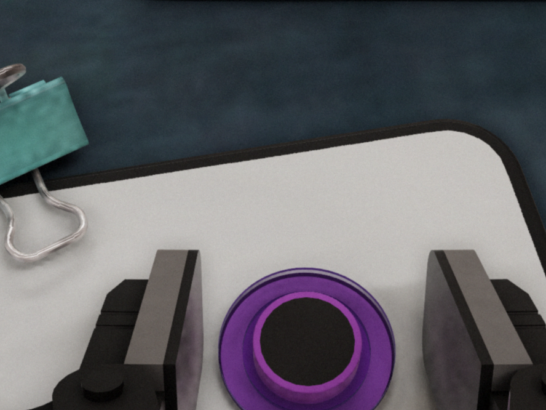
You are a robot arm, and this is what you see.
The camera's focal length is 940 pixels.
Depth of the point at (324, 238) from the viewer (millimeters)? 173 mm
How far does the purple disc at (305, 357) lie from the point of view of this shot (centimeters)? 15.5 cm
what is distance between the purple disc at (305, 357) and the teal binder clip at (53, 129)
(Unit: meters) 0.065 m
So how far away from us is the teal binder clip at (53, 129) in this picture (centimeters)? 17.7 cm
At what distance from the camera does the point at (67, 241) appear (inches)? 6.6 in
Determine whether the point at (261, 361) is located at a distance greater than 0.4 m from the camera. no
